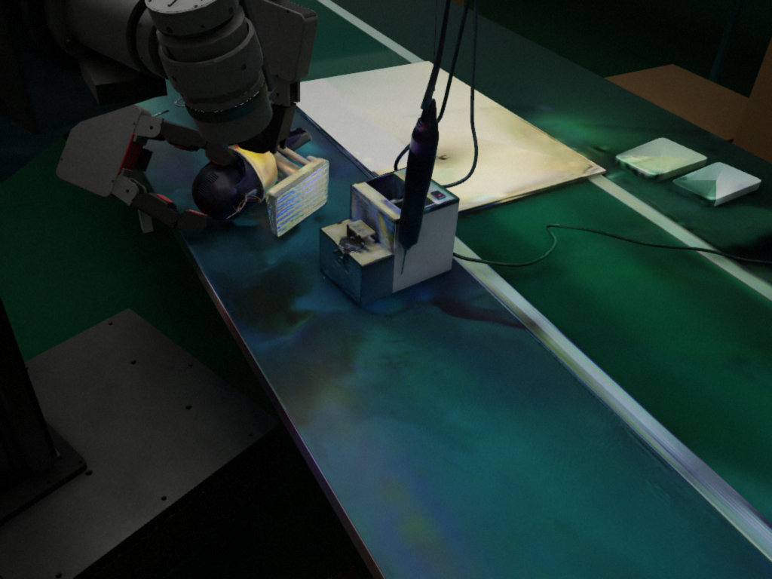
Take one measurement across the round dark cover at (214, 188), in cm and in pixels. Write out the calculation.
Physical span ≈ 8.1 cm
Edge pixels: (193, 182), (234, 195)
Span in the image = √((234 - 193)² + (195 - 182)²) = 43 px
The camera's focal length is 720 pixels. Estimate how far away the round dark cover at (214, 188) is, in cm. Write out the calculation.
Depth = focal length · physical span / span in the image = 720 · 8.1 / 43 = 135.6 cm
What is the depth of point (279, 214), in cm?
127.7
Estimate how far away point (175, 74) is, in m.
0.699
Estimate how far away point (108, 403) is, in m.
1.429
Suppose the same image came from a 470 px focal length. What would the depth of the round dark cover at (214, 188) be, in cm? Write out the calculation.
Depth = focal length · physical span / span in the image = 470 · 8.1 / 43 = 88.5 cm
